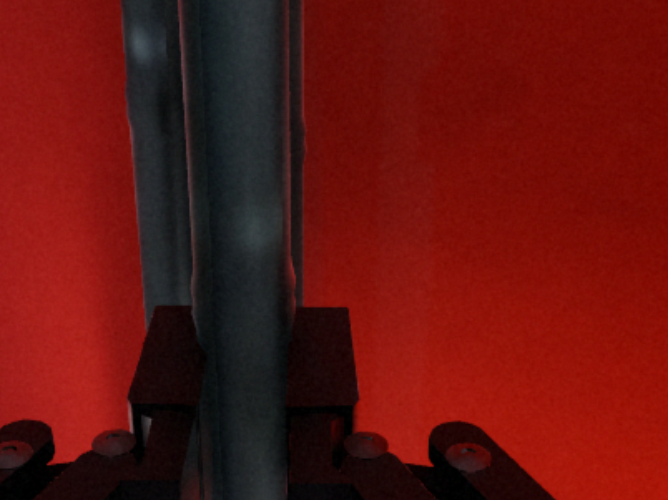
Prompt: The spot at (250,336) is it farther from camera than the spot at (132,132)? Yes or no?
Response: No.

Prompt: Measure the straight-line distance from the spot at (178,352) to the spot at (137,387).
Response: 0.8 centimeters.

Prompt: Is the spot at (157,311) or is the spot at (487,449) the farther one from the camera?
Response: The spot at (157,311).

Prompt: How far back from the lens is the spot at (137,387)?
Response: 11.7 centimeters.

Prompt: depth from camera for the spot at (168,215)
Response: 17.2 centimeters.

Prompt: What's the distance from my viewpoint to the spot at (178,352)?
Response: 12.3 centimeters.

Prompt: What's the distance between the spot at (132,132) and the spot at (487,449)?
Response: 8.4 centimeters.

